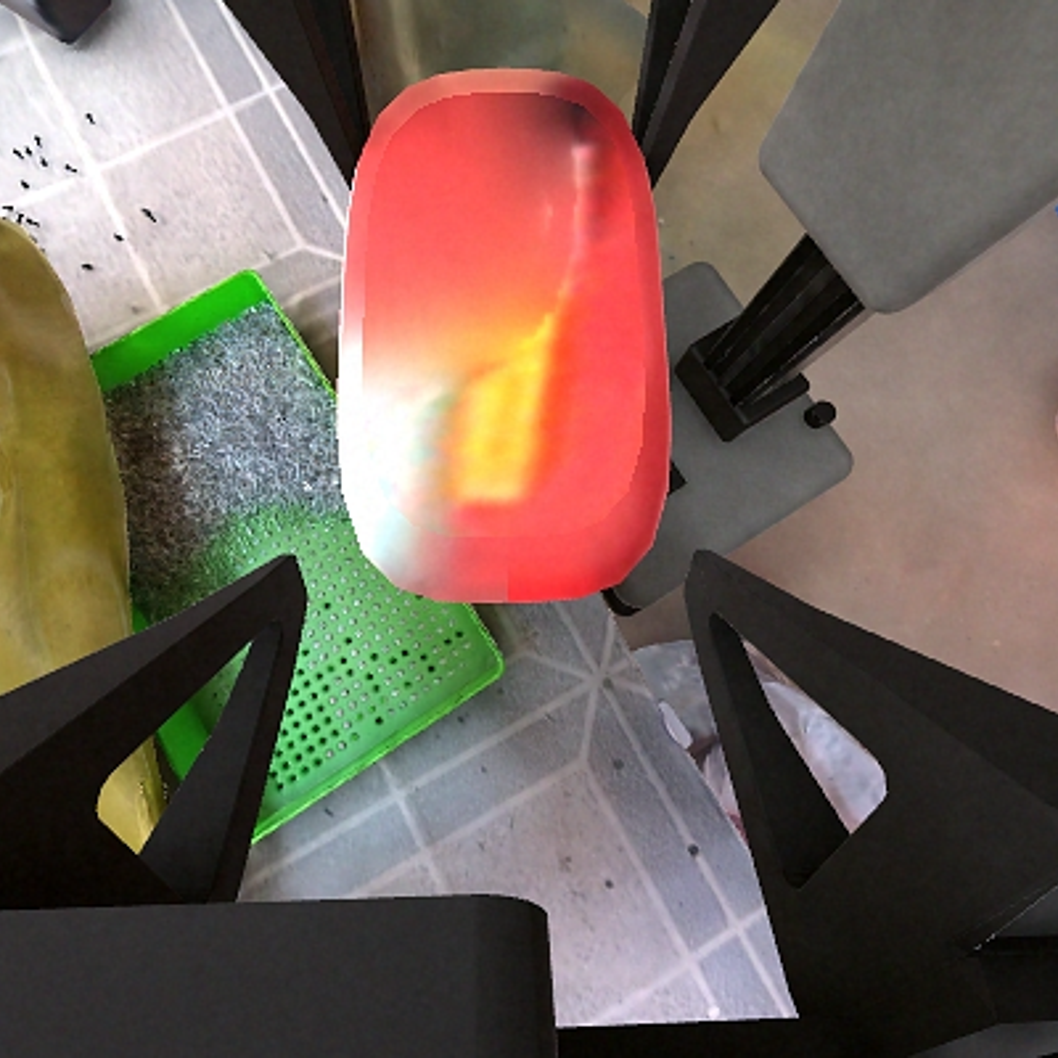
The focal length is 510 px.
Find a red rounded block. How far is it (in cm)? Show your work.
Position in the image: (488, 318)
Opposite edges: (505, 68), (505, 602)
Span in pixels = 602 − 68 = 534 px
Actual span ≈ 14.6 cm
Depth = focal length × actual span ÷ span in pixels = 510 × 14.6 ÷ 534 = 13.9 cm
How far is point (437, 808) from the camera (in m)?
0.261
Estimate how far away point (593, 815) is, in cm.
26.1
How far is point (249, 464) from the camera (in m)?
0.269
